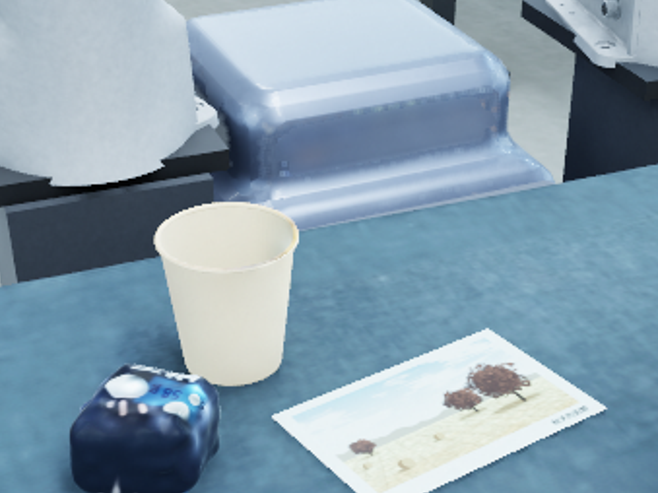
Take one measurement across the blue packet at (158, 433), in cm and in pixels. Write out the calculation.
Real span ≈ 7.1 cm
Endpoints: (71, 426), (218, 438)
Span in the image = √((218 − 71)² + (438 − 426)²) = 147 px
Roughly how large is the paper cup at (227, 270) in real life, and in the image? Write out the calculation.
Real span ≈ 9.8 cm
Endpoints: (227, 202), (227, 385)
Span in the image = 385 − 202 = 183 px
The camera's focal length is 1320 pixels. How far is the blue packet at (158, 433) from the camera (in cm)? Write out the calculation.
Distance from the camera = focal length × real span / span in the image = 1320 × 7.1 / 147 = 63.8 cm
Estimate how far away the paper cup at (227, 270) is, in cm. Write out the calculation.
Distance from the camera = focal length × real span / span in the image = 1320 × 9.8 / 183 = 70.7 cm
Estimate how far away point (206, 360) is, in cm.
68.5
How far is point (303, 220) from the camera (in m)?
0.96
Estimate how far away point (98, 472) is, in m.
0.61
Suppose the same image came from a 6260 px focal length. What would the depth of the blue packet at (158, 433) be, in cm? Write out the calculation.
Distance from the camera = focal length × real span / span in the image = 6260 × 7.1 / 147 = 302.4 cm
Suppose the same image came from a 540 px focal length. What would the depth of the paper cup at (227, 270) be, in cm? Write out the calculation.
Distance from the camera = focal length × real span / span in the image = 540 × 9.8 / 183 = 28.9 cm
